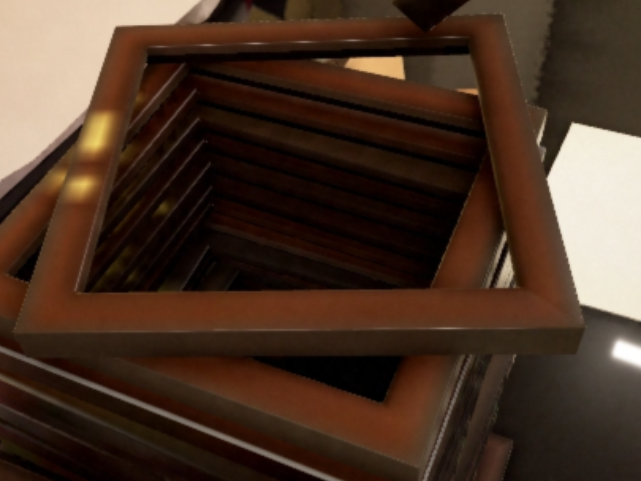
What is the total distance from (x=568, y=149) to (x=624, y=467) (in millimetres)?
295

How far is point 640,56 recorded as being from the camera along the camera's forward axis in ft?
2.672

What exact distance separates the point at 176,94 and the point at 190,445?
179 mm

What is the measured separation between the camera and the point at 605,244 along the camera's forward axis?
0.642 m

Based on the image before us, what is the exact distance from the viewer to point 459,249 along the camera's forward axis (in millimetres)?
297

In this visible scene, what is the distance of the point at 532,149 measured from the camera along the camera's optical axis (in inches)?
12.17

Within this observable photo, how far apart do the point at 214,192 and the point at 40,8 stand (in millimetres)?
477

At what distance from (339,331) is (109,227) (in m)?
0.143

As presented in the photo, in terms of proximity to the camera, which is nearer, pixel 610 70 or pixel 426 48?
pixel 426 48

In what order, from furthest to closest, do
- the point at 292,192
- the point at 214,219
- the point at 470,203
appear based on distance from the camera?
1. the point at 214,219
2. the point at 292,192
3. the point at 470,203

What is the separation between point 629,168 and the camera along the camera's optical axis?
69.8 centimetres

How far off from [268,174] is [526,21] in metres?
0.548

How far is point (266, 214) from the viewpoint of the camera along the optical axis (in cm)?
43.7

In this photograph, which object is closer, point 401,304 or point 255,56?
point 401,304

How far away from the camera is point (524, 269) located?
270 mm

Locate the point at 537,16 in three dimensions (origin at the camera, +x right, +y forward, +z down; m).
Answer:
(0.230, 0.868, -0.237)

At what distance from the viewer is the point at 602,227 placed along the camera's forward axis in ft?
2.147

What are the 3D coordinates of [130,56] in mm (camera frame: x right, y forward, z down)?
(-85, 361, -82)

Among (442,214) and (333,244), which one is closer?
(442,214)

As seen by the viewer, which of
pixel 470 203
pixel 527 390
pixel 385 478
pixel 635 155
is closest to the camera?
pixel 385 478

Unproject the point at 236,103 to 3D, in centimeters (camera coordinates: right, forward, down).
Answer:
(-4.0, 38.6, -6.5)

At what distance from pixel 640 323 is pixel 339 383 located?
8.97 inches

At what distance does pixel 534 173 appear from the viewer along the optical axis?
300 mm
